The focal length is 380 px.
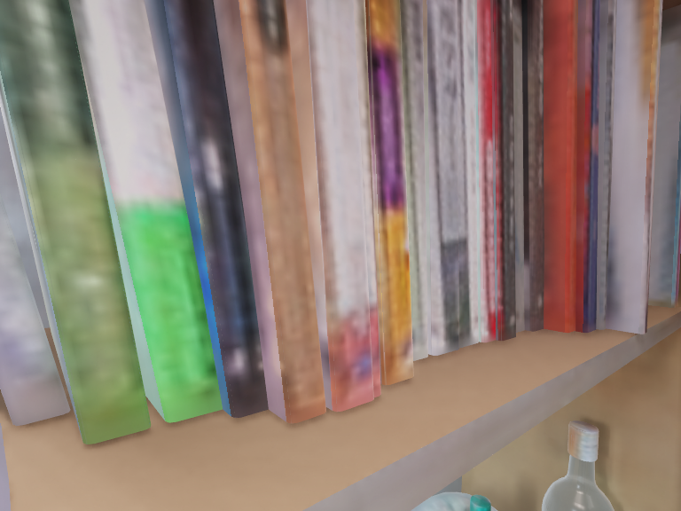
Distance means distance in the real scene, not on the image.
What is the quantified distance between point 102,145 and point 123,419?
83 mm

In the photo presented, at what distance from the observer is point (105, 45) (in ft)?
0.359

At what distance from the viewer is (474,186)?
23.2 centimetres

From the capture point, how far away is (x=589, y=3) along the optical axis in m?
0.259

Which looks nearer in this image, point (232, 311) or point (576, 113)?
point (232, 311)

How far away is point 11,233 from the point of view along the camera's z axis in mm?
120

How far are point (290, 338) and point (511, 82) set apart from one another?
220 millimetres

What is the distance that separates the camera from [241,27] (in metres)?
0.112

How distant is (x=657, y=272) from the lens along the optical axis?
1.408 ft

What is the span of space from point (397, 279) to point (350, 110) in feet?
0.238

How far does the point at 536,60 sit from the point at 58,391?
32.6 centimetres

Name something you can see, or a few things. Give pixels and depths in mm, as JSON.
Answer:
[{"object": "book", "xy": [586, 67], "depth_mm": 264}]

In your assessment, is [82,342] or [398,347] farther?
[398,347]

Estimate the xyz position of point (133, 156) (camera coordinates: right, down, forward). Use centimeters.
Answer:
(-6.3, -3.0, 11.5)

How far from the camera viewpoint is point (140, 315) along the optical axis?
0.121 metres

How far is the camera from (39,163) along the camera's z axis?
0.332 feet

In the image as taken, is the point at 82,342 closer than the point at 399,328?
Yes

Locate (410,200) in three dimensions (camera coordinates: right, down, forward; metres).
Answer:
(0.036, -0.028, 0.193)
